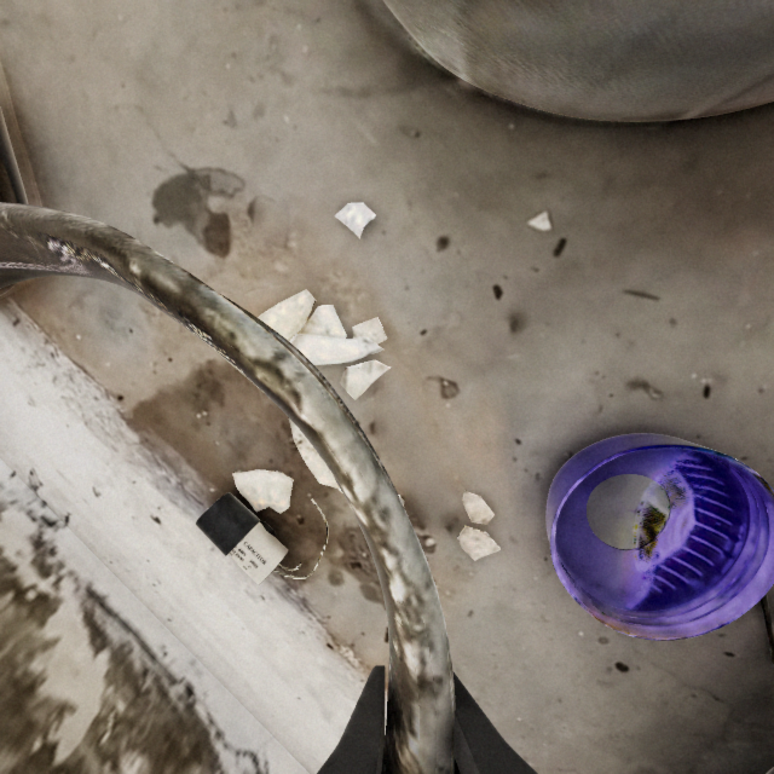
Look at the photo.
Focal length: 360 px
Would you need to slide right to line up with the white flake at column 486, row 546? Yes
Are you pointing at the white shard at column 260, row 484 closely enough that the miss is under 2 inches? No
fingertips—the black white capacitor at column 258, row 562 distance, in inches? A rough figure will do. About 6 inches
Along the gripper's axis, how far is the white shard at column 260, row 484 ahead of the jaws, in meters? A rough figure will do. About 0.15 meters
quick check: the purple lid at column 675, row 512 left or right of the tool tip Right
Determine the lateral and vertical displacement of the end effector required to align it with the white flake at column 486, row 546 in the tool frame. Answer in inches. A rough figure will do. 2 inches right, 1 inch down
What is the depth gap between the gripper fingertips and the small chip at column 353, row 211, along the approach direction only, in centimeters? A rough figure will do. About 12 centimeters
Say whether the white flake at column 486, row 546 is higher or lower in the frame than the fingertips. Higher
